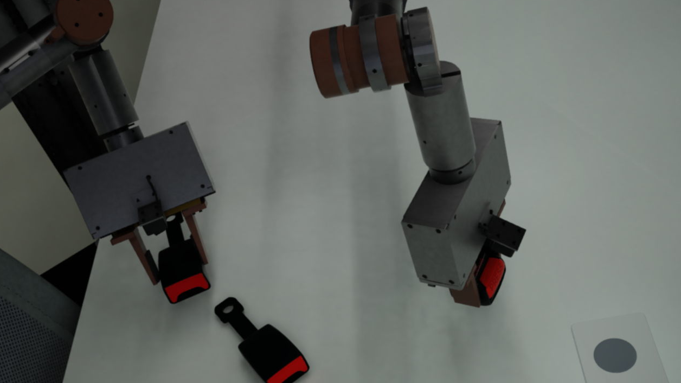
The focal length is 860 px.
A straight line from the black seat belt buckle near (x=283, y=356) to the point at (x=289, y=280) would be 5.5 in long.
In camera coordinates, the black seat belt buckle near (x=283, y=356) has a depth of 35.7 in.
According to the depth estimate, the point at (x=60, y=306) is 42.9 in from the camera.
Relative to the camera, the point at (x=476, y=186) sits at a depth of 30.7 in.
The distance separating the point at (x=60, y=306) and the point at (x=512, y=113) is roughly 25.0 in.
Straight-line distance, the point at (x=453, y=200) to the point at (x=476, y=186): 1.5 in.
